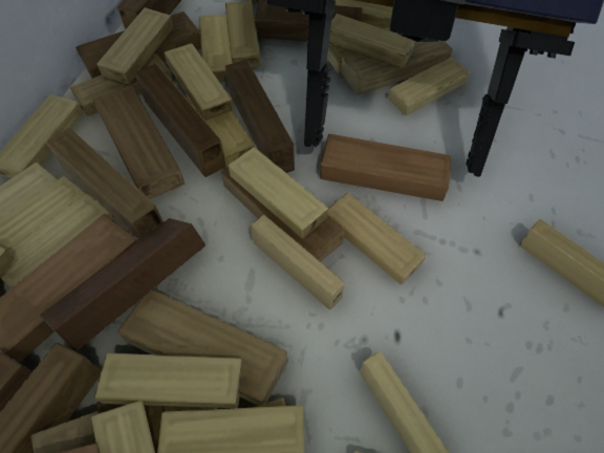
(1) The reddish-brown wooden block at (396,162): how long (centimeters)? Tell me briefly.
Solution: It measures roughly 6.6 cm.
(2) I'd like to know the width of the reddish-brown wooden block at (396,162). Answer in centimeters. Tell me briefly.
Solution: 2.5 cm
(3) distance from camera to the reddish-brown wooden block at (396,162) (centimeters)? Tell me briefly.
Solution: Around 26.4 cm.
